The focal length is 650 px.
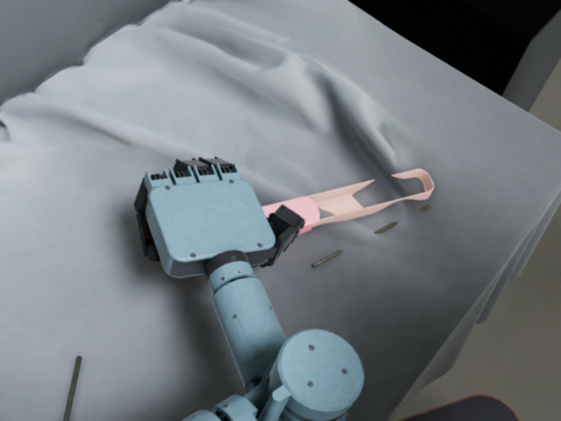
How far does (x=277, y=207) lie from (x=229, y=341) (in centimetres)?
25.8

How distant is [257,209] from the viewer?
643 mm

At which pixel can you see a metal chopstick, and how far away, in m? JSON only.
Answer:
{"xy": [68, 412], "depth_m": 0.651}

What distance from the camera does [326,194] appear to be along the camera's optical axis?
31.71 inches

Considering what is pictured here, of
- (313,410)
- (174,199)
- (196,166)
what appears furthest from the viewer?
(196,166)

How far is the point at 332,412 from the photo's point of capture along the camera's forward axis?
0.435m

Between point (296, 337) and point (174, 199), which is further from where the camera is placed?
point (174, 199)

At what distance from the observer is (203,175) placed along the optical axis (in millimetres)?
655

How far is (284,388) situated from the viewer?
1.425ft

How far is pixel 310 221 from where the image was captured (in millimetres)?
774

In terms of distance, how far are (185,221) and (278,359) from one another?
204 millimetres

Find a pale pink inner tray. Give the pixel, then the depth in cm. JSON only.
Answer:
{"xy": [335, 200], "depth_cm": 81.9}

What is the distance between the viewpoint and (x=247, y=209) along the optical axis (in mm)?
640

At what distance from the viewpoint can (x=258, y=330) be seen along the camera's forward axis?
542 millimetres

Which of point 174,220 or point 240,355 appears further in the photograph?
point 174,220

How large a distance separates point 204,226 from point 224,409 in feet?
0.674

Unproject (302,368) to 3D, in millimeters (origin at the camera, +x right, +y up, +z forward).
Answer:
(15, -109, 447)

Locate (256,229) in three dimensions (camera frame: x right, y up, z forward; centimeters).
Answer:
(-2.3, -1.8, 62.6)

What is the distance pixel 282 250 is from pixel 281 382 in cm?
20.8
